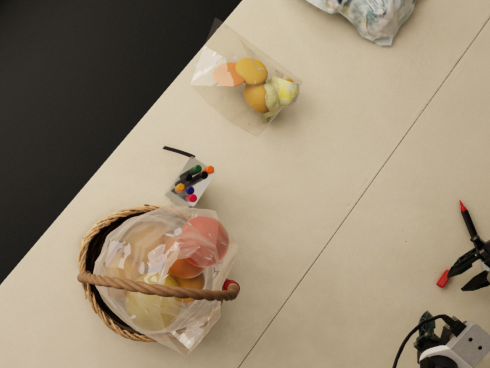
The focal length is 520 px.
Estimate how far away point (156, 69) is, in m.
1.771
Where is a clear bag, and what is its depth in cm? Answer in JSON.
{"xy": [236, 70], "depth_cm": 89.9}
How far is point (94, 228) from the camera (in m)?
0.787
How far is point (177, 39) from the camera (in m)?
1.794
